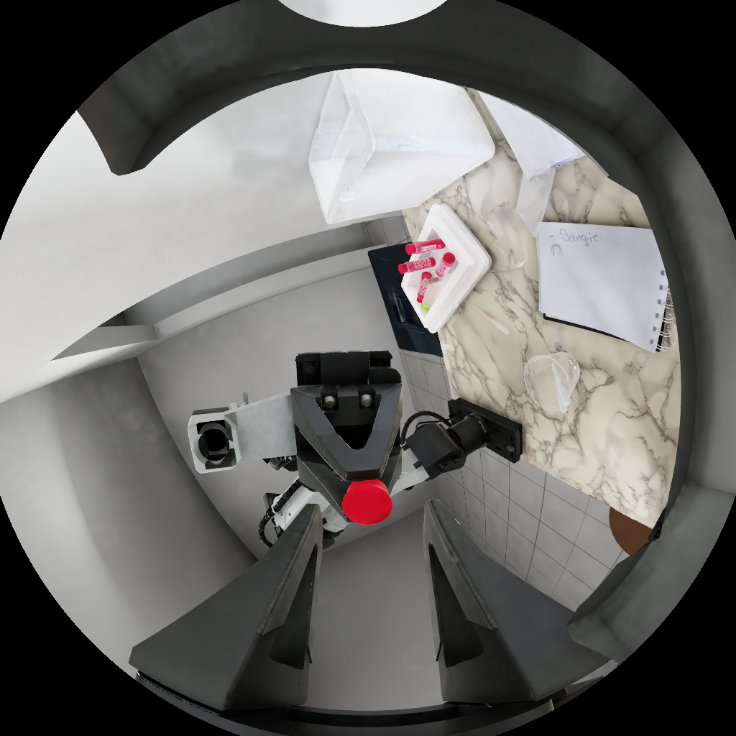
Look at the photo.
distance from camera to the white open-top container at pixel <412, 152> = 202 mm
distance from camera to the red vial cap at pixel <359, 504> = 88 mm
distance from camera to the clear plastic sleeve at pixel <525, 208> = 231 mm
distance from camera to the white spiral notebook at pixel <626, 290> = 156 mm
distance from camera to the point at <633, 256> = 136 mm
distance from camera to the point at <420, 452> = 409 mm
